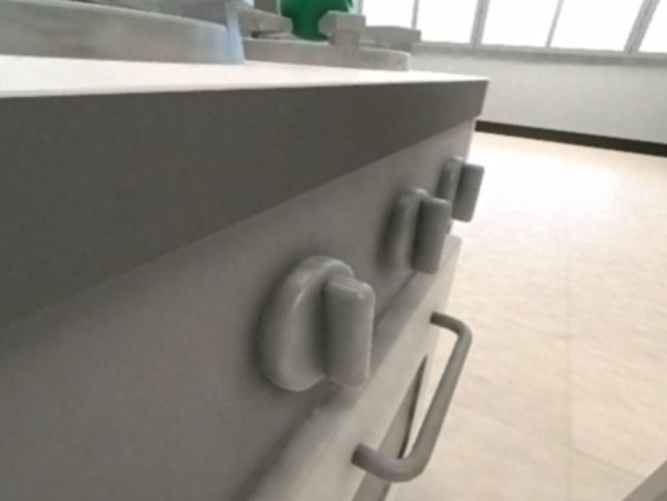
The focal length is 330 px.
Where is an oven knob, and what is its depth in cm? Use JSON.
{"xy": [305, 331], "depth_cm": 7.8}
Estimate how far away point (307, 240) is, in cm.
8.4
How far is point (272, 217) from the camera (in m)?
0.069
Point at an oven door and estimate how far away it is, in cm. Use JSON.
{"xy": [338, 492], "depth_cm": 14.0}
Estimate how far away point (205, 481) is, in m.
0.076
